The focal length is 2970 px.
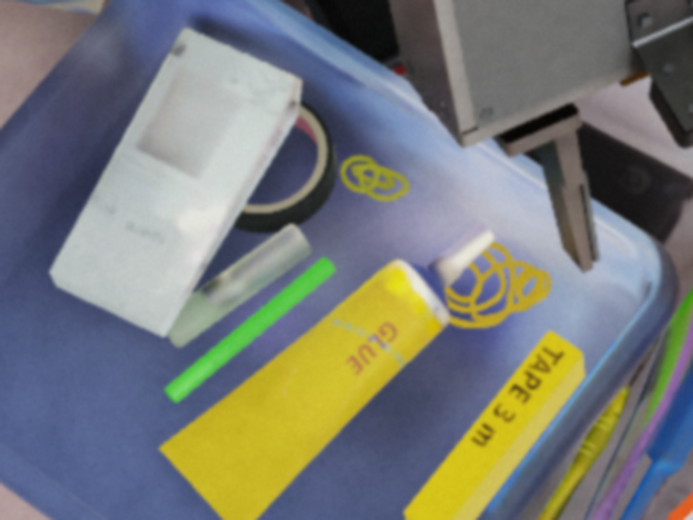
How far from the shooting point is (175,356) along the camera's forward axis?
113.7 centimetres

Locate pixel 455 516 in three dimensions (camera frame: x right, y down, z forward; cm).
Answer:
(3.9, 9.2, 106.6)

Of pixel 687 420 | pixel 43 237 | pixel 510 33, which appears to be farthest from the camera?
pixel 43 237

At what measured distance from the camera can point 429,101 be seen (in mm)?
950

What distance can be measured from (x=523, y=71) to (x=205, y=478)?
250 mm

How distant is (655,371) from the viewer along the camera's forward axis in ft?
3.606

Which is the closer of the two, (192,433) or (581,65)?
(581,65)

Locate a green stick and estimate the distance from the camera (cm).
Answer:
[312, 278], 113.6 cm

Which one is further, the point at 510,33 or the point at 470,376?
the point at 470,376

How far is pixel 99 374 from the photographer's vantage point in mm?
1138

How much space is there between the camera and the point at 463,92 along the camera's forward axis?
3.029 ft

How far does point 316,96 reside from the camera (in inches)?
45.36

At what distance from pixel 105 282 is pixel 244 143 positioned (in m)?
0.075

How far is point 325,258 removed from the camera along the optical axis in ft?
3.735

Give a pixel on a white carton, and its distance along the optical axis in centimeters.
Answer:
[199, 86], 115.7 centimeters

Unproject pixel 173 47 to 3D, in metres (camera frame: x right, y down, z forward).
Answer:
(-0.068, -0.083, 1.168)

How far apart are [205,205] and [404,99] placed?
0.089 meters

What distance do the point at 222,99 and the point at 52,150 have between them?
0.068 meters

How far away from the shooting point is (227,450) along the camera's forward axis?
43.50 inches
